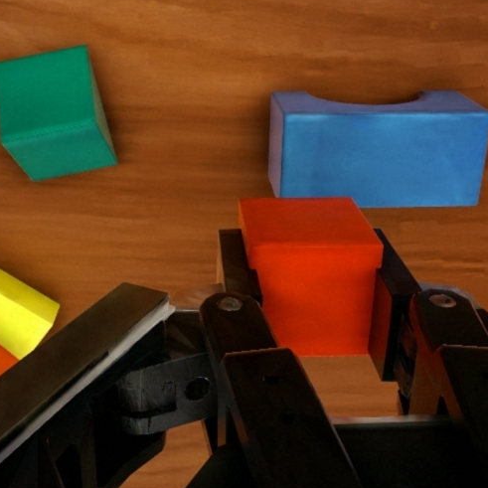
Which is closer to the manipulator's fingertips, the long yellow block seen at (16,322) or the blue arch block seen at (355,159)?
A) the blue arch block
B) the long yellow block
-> A) the blue arch block
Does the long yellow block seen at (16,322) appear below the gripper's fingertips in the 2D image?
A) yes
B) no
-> A) yes
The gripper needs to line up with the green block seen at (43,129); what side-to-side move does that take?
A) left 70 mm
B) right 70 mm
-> A) left 70 mm
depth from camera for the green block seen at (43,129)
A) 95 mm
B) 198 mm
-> B) 198 mm
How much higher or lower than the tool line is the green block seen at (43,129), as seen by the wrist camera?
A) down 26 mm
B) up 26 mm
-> B) up 26 mm
